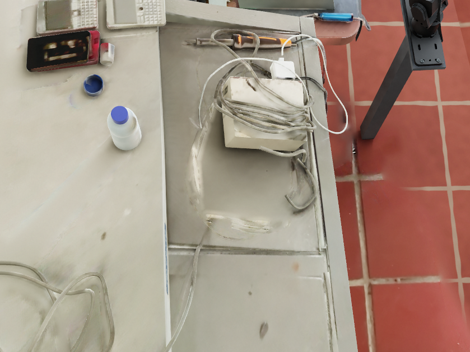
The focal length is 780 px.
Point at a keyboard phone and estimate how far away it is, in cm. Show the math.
Pixel: (124, 3)
Opposite edges: (106, 11), (165, 9)
Span in pixels = √((165 - 106)² + (11 - 9)²) = 59 px
Real span ≈ 11.0 cm
Depth = focal length · real span / span in pixels = 780 · 11.0 / 59 = 145.4 cm
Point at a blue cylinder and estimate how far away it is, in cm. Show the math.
Pixel: (334, 15)
Opposite edges: (313, 16), (352, 17)
Span in pixels = √((352 - 313)² + (17 - 16)²) = 39 px
Real span ≈ 9.4 cm
Depth = focal length · real span / span in pixels = 780 · 9.4 / 39 = 188.0 cm
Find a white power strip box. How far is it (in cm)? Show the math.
Pixel: (271, 127)
Opposite edges: (213, 98), (309, 117)
Span in pixels = √((309 - 213)² + (117 - 98)²) = 98 px
Real span ≈ 19.0 cm
Depth = focal length · real span / span in pixels = 780 · 19.0 / 98 = 151.2 cm
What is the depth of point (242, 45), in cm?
162.6
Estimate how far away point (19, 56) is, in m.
1.457
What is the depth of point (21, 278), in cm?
132.7
